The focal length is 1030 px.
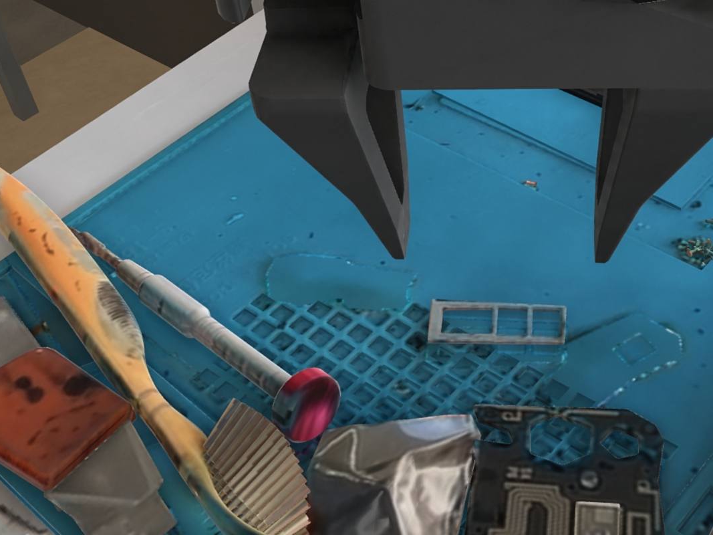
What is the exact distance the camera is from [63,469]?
0.880 ft

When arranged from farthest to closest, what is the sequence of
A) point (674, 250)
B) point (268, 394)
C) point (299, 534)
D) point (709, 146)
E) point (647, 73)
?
point (709, 146)
point (674, 250)
point (268, 394)
point (299, 534)
point (647, 73)

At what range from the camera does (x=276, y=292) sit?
32.0 cm

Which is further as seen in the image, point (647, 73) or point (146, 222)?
point (146, 222)

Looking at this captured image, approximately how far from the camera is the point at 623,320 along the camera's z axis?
296 mm

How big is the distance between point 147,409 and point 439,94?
16.8cm

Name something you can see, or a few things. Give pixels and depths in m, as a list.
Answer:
- red-capped screwdriver (309,414): 0.272 m
- toothbrush (279,497): 0.250 m
- black shield (597,497): 0.252 m

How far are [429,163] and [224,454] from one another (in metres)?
0.137

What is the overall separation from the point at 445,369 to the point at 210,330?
0.068 metres

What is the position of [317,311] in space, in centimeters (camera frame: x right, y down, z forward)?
(-1.2, 1.4, 31.3)

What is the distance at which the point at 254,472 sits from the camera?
0.841ft

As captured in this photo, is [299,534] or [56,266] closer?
[299,534]

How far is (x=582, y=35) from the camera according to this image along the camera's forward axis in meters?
0.187

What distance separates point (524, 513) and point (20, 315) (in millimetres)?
170

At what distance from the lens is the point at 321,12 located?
0.213 meters

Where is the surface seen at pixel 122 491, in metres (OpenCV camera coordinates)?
(-0.060, 0.057, 0.264)

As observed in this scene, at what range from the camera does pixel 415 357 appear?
0.296 m

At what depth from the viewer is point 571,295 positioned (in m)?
0.305
